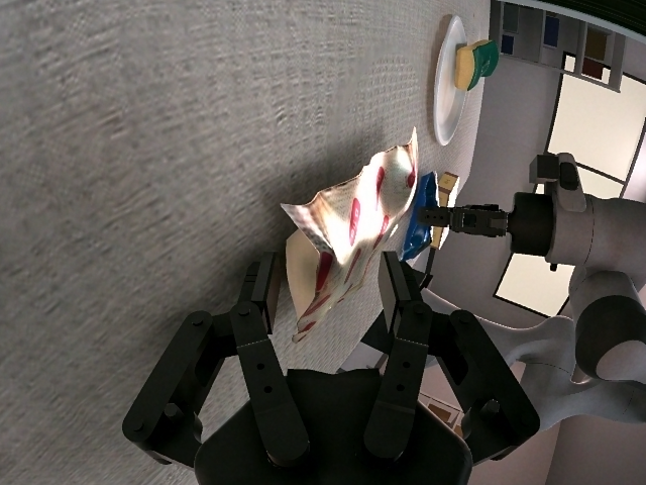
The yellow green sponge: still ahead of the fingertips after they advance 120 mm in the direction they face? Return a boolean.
True
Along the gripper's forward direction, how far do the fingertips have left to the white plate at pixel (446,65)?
271 mm.
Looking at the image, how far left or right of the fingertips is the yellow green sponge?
Right 184 mm.
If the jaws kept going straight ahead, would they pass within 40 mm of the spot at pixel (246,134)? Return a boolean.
False
